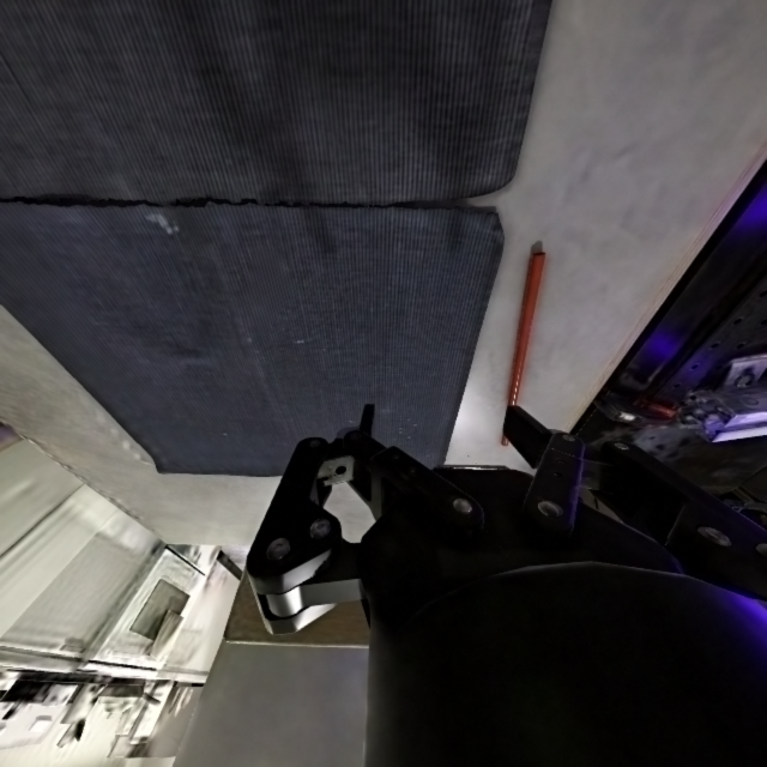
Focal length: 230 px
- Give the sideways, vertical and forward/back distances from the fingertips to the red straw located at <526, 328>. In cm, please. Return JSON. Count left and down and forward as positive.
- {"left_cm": -8.9, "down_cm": -5.0, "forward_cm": 6.2}
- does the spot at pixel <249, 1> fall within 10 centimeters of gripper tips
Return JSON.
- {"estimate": false}
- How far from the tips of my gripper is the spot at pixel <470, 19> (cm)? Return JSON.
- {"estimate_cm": 20.9}
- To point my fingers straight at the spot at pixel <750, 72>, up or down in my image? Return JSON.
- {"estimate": "up"}
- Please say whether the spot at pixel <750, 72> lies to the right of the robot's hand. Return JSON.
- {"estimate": true}
